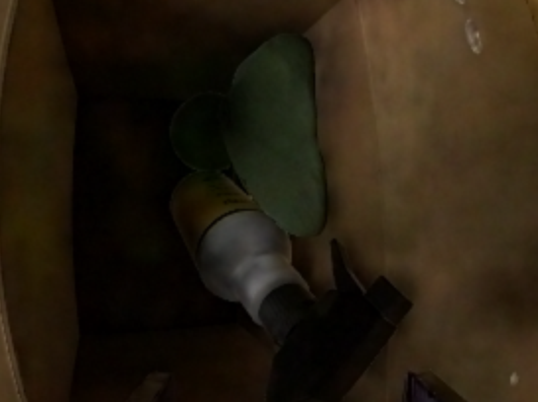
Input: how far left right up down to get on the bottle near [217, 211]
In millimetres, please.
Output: Left by 43 millimetres / up by 60 millimetres.
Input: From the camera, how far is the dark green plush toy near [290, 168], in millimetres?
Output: 209 millimetres.
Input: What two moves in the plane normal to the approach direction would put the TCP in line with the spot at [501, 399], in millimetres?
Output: Right by 81 millimetres / down by 18 millimetres.
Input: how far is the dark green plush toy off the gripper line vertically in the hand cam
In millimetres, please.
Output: Up by 84 millimetres.
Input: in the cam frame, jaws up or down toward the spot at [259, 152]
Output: Up.
